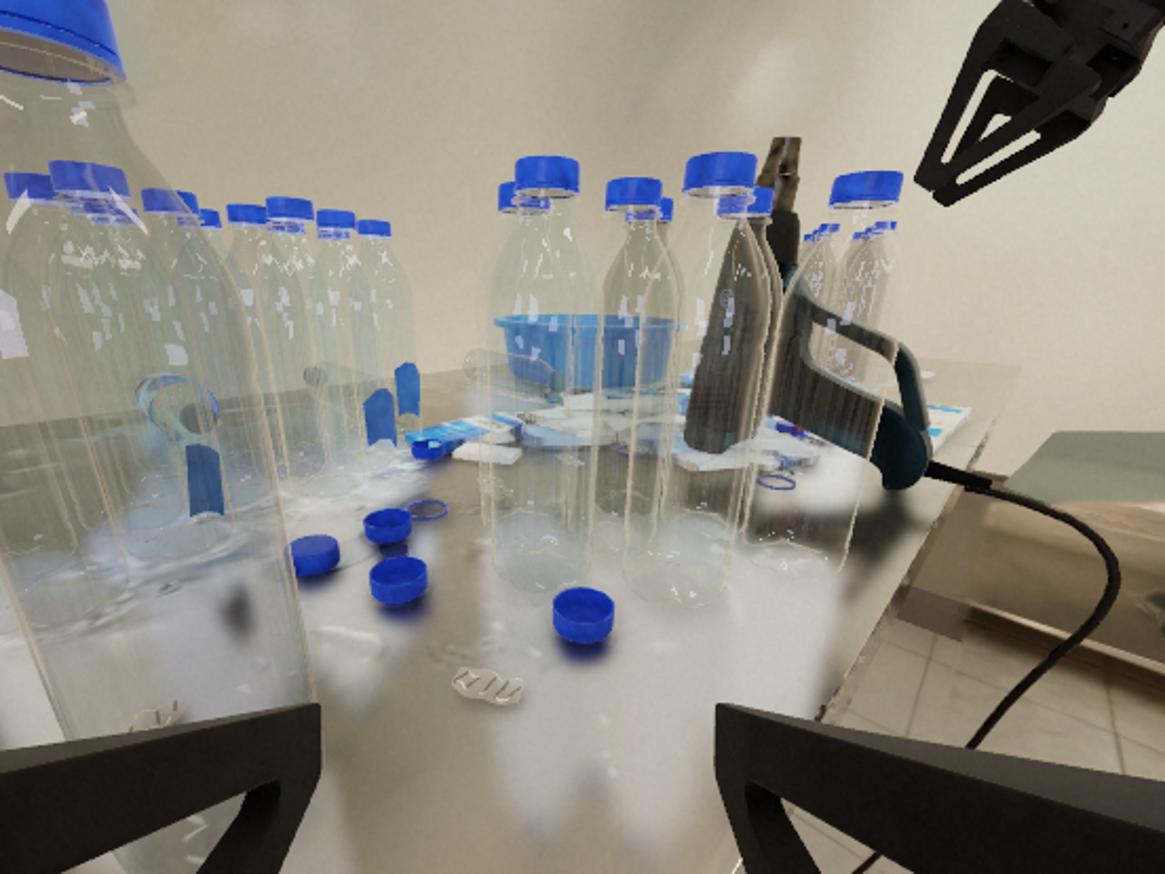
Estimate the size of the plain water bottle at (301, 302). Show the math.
Real size ≈ 20.0 cm
Edges: (283, 196), (335, 495)
Size in the image = √((335 − 283)² + (495 − 196)²) = 303 px
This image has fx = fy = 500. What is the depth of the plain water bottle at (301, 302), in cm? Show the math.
Distance = focal length × real size ÷ size in the image = 500 × 20.0 ÷ 303 = 33.0 cm
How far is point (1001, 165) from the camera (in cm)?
35.4
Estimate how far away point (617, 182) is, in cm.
24.3
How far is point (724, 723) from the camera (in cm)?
8.9
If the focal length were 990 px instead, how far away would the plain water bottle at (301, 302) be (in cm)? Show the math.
Distance = focal length × real size ÷ size in the image = 990 × 20.0 ÷ 303 = 65.3 cm
